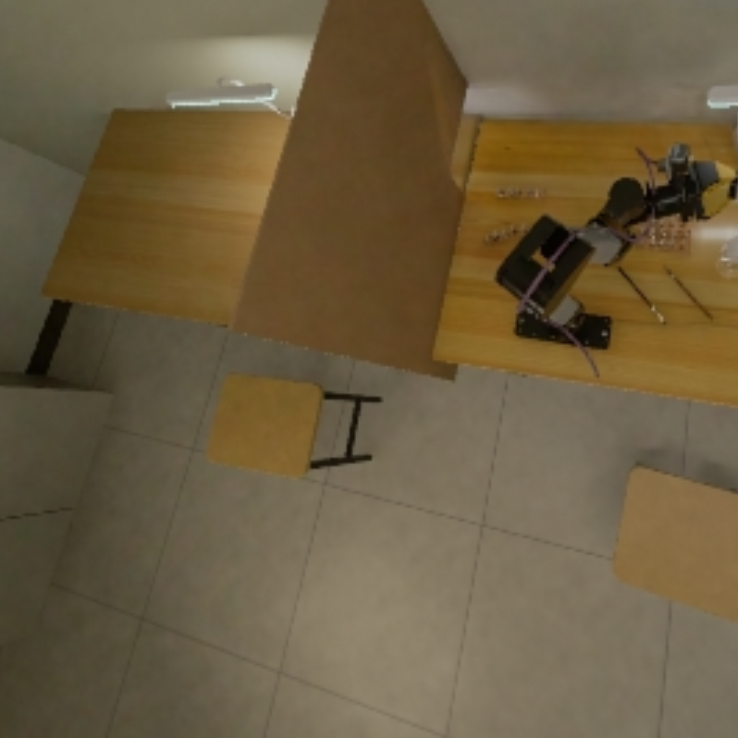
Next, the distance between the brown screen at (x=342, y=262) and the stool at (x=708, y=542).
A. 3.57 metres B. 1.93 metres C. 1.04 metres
C
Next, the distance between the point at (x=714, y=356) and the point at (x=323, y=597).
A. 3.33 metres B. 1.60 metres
B
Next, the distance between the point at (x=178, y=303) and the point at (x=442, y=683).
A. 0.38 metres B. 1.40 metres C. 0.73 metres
B
